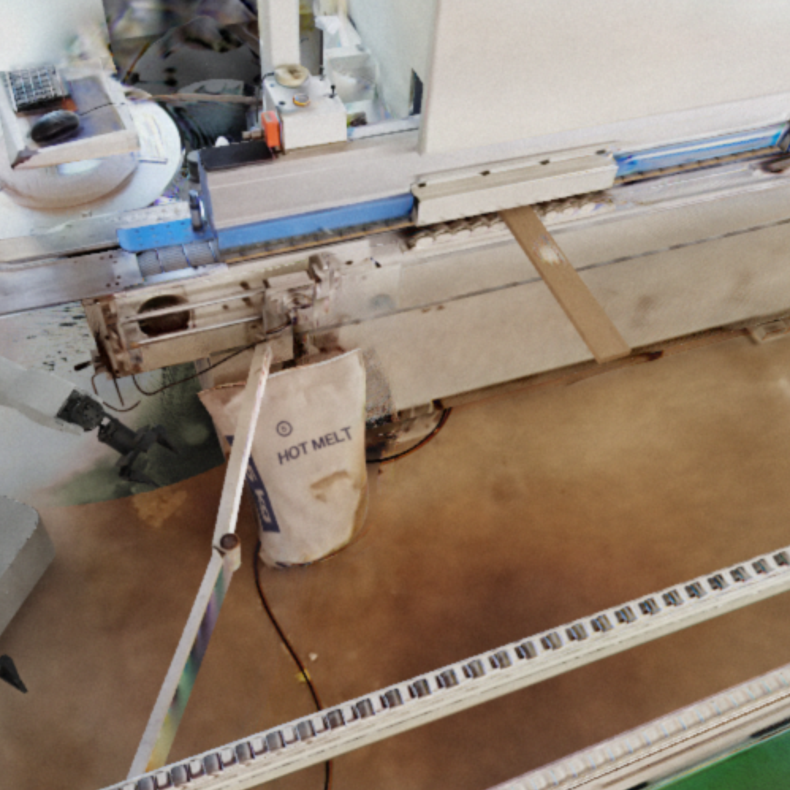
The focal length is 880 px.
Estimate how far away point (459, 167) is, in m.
2.139
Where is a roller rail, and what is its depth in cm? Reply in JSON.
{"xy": [507, 664], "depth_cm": 149.8}
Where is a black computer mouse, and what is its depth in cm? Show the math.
Location: (51, 124)
Endpoints: (30, 134), (78, 118)
Apparent span = sqrt((78 - 30)^2 + (134 - 118)^2) = 51 px
Physical span: about 10.5 cm
Depth = focal length * physical span / apparent span = 880 * 10.5 / 51 = 181.2 cm
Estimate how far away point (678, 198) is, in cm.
252.1
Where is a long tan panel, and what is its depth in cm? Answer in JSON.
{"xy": [550, 271], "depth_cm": 212.6}
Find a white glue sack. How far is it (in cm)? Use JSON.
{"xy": [314, 485], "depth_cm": 241.7}
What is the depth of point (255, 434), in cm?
232.3
